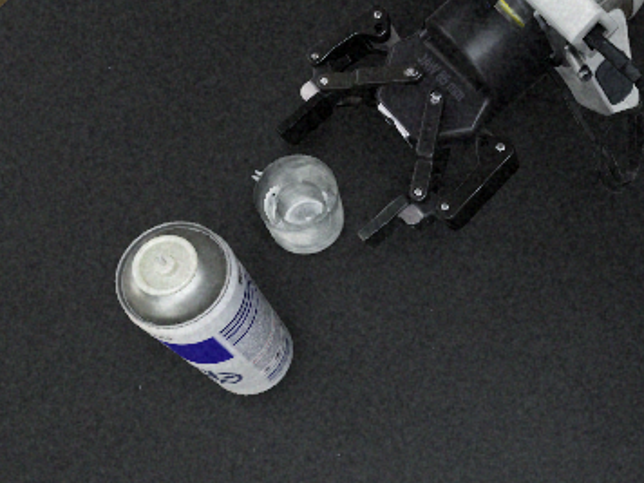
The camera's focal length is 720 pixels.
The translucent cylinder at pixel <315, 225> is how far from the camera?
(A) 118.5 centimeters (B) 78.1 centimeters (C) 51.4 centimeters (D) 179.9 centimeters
(C) 51.4 centimeters

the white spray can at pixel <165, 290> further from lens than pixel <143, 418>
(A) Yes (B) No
(B) No

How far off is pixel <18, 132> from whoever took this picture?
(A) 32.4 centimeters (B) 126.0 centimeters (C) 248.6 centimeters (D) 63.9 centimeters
(D) 63.9 centimeters

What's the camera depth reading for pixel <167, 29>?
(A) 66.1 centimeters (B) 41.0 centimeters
(A) 66.1 centimeters

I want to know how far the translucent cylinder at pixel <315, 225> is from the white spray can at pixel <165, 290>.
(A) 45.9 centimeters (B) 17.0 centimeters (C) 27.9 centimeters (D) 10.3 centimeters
(B) 17.0 centimeters

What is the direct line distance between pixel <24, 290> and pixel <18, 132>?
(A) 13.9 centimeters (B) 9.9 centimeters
(A) 13.9 centimeters

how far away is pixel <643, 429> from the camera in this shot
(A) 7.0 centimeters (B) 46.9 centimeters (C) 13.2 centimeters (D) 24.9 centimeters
(B) 46.9 centimeters

